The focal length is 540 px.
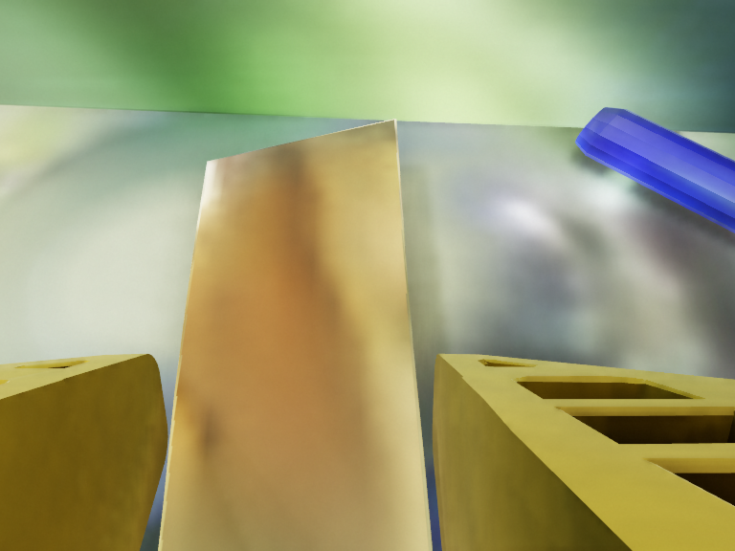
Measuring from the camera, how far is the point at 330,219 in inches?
3.18

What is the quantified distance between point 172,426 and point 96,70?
0.075m

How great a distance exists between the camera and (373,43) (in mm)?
92

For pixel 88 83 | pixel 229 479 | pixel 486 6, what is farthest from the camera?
pixel 88 83

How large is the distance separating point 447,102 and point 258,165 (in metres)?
0.039

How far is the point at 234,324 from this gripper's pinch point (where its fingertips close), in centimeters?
1.2

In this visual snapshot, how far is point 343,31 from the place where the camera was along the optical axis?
91 mm

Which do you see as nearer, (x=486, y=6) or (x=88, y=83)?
(x=486, y=6)

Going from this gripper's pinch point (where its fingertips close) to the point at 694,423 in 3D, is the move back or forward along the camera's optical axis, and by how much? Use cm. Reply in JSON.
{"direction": "back", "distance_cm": 3.5}

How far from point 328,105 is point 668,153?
0.060 metres

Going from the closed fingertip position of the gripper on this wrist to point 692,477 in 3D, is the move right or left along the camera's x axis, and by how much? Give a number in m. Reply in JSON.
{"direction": "right", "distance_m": 0.023}

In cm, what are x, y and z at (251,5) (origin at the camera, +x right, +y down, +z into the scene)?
(-1.9, -4.4, 8.8)

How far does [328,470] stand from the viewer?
62 millimetres

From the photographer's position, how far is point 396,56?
0.309ft

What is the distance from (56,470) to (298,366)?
1.16 inches

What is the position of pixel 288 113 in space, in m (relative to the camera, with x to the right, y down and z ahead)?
(-0.016, -0.032, 0.108)

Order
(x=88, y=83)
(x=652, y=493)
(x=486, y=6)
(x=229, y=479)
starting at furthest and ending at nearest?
(x=88, y=83)
(x=486, y=6)
(x=229, y=479)
(x=652, y=493)

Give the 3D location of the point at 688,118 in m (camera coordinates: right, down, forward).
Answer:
(0.059, -0.029, 0.099)

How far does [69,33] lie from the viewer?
0.097 meters

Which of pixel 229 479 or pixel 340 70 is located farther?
pixel 340 70

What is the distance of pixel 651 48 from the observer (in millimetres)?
88

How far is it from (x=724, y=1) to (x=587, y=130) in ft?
0.083

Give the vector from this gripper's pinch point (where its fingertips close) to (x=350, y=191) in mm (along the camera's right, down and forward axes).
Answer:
(6, -27, 14)

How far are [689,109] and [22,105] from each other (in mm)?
132

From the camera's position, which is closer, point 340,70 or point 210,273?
point 210,273

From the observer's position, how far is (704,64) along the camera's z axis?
90 millimetres

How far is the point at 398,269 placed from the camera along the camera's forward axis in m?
0.076
